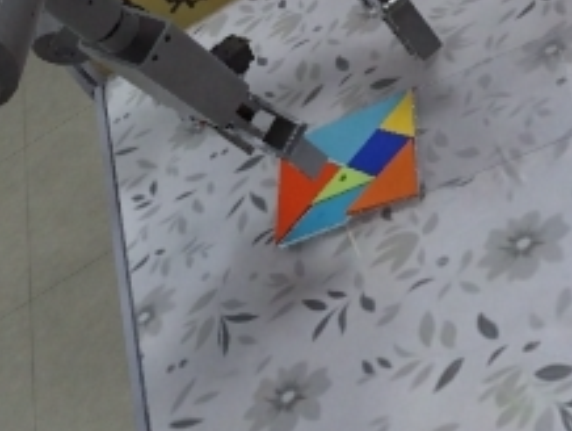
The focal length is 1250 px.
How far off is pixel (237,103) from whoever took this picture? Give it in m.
0.957
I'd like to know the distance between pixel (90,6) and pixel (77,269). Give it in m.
1.840
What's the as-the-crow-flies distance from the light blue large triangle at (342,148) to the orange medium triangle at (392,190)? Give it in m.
0.099
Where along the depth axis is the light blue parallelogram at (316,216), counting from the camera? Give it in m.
1.122
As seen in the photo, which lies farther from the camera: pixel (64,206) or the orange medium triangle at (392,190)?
pixel (64,206)
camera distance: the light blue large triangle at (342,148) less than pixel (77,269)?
yes
